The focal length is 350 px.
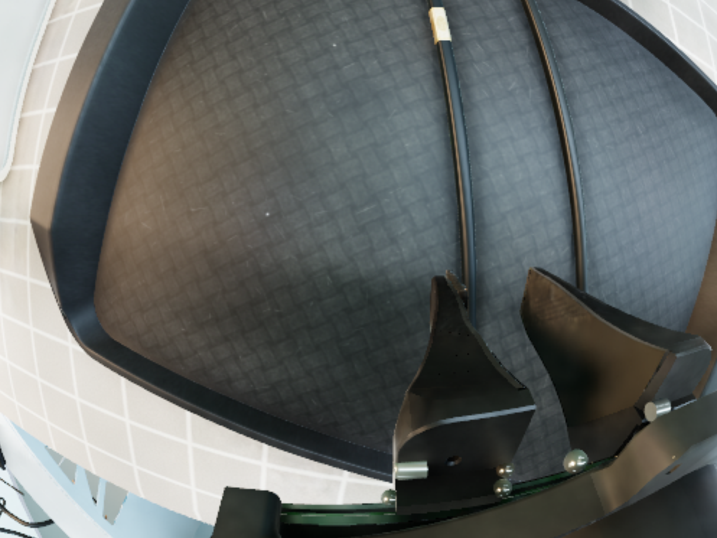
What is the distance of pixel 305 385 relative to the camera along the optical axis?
16.5 centimetres

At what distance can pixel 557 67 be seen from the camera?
0.14 meters

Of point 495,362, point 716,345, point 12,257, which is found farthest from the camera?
point 12,257

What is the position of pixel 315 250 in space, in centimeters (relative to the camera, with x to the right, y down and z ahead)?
(-1.9, -0.8, 15.7)

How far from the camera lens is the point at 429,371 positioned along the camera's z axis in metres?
0.07

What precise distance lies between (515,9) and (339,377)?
214 mm

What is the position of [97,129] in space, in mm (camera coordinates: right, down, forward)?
(-129, -71, 130)

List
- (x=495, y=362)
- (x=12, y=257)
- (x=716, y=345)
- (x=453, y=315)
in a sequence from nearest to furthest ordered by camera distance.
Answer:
(x=495, y=362), (x=453, y=315), (x=716, y=345), (x=12, y=257)

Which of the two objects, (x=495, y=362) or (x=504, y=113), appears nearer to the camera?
(x=495, y=362)

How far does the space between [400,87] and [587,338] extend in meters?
0.13

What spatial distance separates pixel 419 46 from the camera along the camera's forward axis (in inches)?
5.62

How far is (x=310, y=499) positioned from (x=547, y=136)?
0.791 ft

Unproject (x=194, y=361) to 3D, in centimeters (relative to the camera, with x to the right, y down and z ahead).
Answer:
(-8.6, 4.9, 16.5)

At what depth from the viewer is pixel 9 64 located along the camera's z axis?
0.12m

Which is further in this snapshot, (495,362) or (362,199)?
(362,199)

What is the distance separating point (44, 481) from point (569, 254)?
481 mm

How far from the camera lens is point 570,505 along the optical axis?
0.108 ft

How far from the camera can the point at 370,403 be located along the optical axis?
0.17 meters

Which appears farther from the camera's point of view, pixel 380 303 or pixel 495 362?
pixel 380 303

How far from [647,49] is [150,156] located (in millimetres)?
301

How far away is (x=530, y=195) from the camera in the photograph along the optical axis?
151 millimetres

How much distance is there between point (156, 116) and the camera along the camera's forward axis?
149mm

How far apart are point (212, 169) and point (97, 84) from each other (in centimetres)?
7.8
